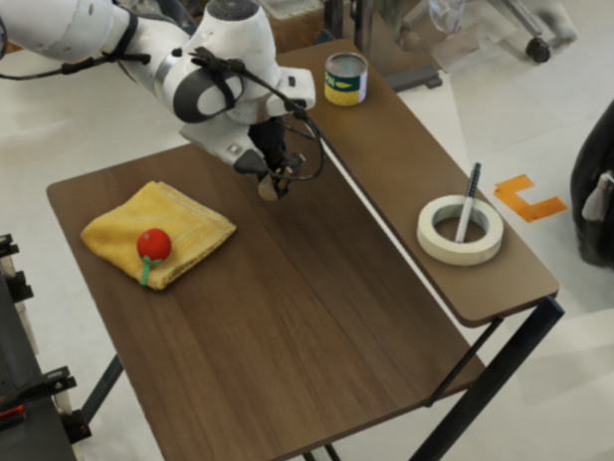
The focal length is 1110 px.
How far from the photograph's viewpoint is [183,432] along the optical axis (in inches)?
56.99

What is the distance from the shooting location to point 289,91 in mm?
1545

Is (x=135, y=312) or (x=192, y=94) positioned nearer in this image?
(x=192, y=94)

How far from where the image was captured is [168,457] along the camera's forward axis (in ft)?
4.659

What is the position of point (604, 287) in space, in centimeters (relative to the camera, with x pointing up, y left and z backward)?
(-13.1, -68.9, -259.3)

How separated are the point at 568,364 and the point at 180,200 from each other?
1083mm

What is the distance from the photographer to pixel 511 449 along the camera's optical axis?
2276 millimetres

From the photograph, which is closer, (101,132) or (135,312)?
(135,312)

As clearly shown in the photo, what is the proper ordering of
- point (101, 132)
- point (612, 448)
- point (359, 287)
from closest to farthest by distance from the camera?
point (359, 287) < point (612, 448) < point (101, 132)

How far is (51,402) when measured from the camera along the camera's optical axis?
55.16 inches

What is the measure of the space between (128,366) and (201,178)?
1.288 feet

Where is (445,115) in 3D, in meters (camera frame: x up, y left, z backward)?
(0.311, -0.376, -3.030)

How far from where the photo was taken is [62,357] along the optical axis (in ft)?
7.965

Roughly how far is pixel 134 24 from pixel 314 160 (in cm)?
46.9

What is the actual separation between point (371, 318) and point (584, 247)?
4.065 ft

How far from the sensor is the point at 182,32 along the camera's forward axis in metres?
1.499

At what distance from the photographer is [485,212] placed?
1525 mm
